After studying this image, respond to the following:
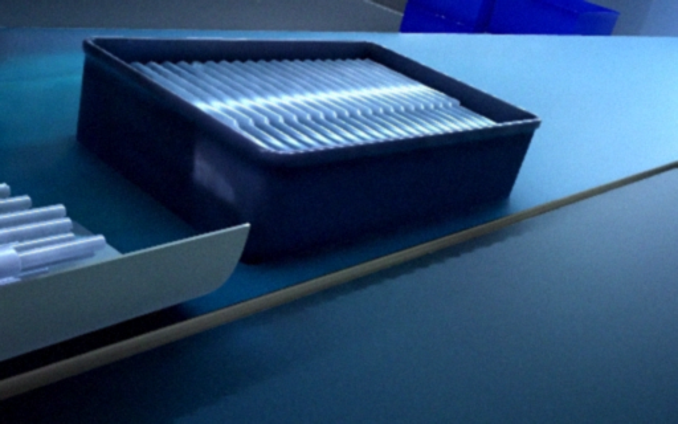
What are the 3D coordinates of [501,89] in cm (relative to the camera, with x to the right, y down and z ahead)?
(18.1, -13.6, 90.7)

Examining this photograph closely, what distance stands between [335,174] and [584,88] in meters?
0.709

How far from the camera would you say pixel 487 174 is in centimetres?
54.2

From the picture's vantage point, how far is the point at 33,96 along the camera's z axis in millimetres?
536

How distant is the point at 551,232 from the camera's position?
22.46 inches

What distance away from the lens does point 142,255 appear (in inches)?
11.24

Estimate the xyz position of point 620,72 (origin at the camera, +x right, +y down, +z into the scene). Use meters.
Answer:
(0.421, -0.209, 1.217)

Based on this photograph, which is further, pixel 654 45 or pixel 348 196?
pixel 654 45

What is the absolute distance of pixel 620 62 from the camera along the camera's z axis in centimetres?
129.9

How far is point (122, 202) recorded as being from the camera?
1.414ft

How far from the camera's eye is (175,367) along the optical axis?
1.079 feet

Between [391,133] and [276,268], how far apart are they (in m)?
0.136

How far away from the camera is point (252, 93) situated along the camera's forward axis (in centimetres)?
49.3

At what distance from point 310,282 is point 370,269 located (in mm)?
50

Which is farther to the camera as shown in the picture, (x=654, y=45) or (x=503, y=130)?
(x=654, y=45)

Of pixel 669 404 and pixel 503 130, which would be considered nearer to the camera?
pixel 669 404

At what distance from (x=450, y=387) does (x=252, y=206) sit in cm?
12.5
